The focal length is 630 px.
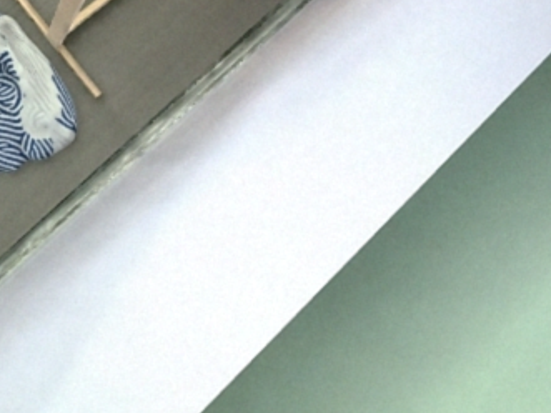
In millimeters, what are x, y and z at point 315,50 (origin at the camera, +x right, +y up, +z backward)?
(52, 219, -917)

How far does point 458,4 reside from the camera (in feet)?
2.060

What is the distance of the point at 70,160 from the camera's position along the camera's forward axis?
1182 mm

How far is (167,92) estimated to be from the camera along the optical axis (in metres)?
1.258

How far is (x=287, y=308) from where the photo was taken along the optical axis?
358 mm

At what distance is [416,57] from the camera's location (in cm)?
57.9

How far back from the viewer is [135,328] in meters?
0.488

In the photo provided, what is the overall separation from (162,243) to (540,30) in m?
0.376

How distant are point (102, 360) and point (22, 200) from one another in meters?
0.763

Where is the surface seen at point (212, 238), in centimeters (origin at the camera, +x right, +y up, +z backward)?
(-5.6, -2.8, -54.4)

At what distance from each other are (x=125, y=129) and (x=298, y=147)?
71.3cm

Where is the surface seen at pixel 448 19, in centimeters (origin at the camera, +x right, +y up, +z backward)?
(15.3, 16.9, -61.0)

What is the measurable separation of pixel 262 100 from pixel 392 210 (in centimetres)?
54.0

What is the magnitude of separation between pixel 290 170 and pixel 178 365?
0.738 ft

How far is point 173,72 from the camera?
49.70 inches

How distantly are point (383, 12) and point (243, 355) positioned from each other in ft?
1.937

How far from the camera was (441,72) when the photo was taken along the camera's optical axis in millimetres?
507

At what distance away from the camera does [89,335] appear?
0.551 meters
